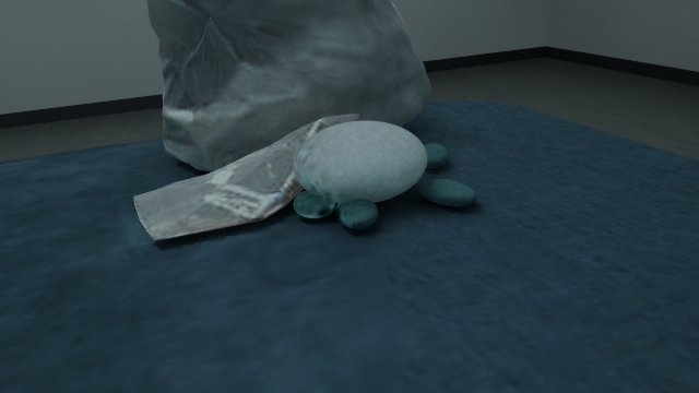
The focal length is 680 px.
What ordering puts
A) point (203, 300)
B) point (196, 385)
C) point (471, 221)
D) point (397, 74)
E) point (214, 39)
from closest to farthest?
point (196, 385)
point (203, 300)
point (471, 221)
point (214, 39)
point (397, 74)

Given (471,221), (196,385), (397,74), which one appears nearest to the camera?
(196,385)

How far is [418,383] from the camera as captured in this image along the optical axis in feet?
0.61

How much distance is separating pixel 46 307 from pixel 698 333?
21.4cm

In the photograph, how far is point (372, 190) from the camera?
290 millimetres

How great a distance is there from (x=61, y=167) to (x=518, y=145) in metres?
0.27

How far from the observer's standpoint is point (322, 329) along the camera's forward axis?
0.21m

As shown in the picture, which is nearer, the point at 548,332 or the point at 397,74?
the point at 548,332

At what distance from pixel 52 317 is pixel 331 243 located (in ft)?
0.35

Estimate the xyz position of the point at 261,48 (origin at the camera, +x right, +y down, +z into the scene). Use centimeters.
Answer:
(-4.8, -8.0, 36.7)

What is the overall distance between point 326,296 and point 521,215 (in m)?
0.10

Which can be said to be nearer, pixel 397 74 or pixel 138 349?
pixel 138 349

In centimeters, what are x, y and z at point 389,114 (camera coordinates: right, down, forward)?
(2.5, -5.1, 41.6)

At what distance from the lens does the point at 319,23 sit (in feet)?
1.24

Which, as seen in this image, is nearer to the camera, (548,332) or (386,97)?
(548,332)

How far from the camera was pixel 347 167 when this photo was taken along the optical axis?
287 millimetres

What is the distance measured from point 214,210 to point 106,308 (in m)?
0.07

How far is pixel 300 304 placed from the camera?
23.1 centimetres

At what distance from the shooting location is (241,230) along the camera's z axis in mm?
295

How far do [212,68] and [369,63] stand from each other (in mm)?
93

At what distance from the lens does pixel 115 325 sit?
0.736 ft

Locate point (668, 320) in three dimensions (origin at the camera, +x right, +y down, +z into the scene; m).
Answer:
(0.098, 0.038, 0.208)

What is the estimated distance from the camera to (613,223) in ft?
0.92
